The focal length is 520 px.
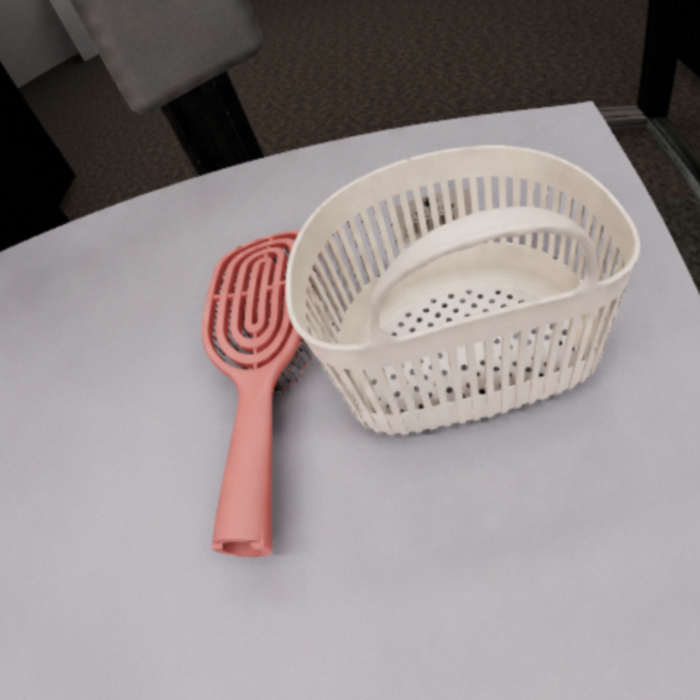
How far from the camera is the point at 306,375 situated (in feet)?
1.075

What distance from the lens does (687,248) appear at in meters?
1.086

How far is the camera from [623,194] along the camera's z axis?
34.7 cm

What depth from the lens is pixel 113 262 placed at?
452 millimetres

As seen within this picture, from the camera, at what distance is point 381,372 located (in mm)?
220

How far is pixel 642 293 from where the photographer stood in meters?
0.298

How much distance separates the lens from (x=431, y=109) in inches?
64.13

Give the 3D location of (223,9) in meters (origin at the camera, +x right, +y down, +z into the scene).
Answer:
(-0.140, -0.361, 0.459)

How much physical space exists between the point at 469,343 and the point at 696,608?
0.591 feet

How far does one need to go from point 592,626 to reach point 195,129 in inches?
28.65

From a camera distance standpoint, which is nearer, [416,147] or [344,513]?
[344,513]

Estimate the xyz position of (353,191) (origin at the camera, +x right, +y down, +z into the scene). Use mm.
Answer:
(1, -83, 261)

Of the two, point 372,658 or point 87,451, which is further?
point 87,451

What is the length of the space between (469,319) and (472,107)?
1.647 metres

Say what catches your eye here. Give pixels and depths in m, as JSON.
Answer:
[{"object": "pink hairbrush", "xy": [248, 486], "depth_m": 0.257}, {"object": "white slotted basket", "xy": [448, 233], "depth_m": 0.151}]

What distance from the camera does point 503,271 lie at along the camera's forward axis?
0.324m

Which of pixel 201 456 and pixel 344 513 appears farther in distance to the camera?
pixel 201 456

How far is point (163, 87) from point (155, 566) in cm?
47.2
